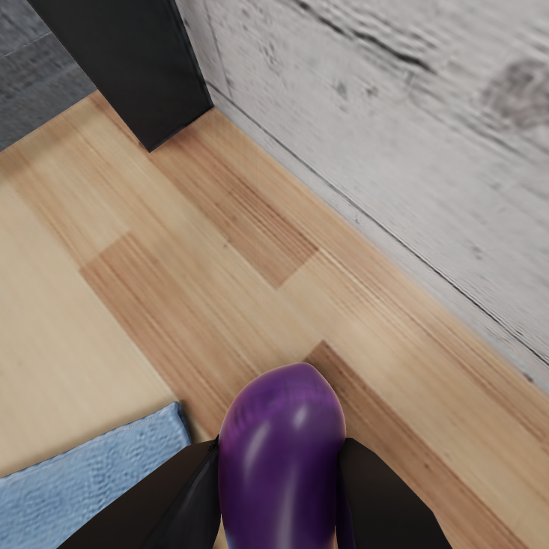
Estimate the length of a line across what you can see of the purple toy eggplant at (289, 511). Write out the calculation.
True span ~ 3.0 cm
Opposite edges: (221, 514), (335, 510)
Apparent span = sqrt((335 - 221)**2 + (514 - 510)**2) = 114 px
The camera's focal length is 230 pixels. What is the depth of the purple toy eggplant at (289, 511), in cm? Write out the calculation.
Depth = focal length * true span / apparent span = 230 * 3.0 / 114 = 6.1 cm
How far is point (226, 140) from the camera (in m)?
0.13
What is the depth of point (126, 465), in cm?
8.6
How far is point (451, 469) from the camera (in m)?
0.09
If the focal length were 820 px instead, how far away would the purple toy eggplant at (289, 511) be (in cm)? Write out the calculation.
Depth = focal length * true span / apparent span = 820 * 3.0 / 114 = 21.6 cm
